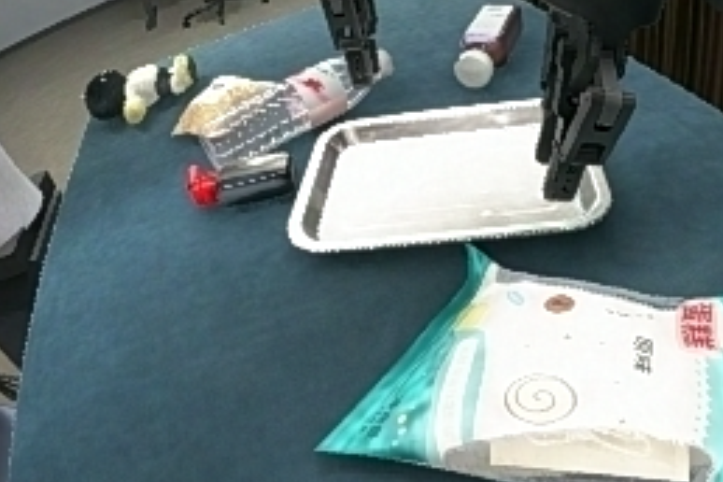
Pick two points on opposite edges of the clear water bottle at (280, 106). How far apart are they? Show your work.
Actual size ≈ 5.8 cm
Opposite edges: (271, 88), (296, 137)
Apparent size = √((296 − 271)² + (137 − 88)²) = 55 px
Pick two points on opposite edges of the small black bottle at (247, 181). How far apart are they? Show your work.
Actual size ≈ 8.0 cm
Opposite edges: (215, 188), (299, 171)
Apparent size = √((299 − 215)² + (188 − 171)²) = 86 px
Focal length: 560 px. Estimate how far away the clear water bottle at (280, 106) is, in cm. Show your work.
Depth = focal length × actual size / apparent size = 560 × 5.8 / 55 = 59.1 cm
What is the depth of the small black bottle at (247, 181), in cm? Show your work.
Depth = focal length × actual size / apparent size = 560 × 8.0 / 86 = 52.1 cm
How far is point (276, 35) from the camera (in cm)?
88.6
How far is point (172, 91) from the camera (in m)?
0.764
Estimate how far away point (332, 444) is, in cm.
28.8
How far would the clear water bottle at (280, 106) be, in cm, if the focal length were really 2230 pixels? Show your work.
Depth = focal length × actual size / apparent size = 2230 × 5.8 / 55 = 235.2 cm
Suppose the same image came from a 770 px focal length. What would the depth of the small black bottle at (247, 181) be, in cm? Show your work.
Depth = focal length × actual size / apparent size = 770 × 8.0 / 86 = 71.6 cm
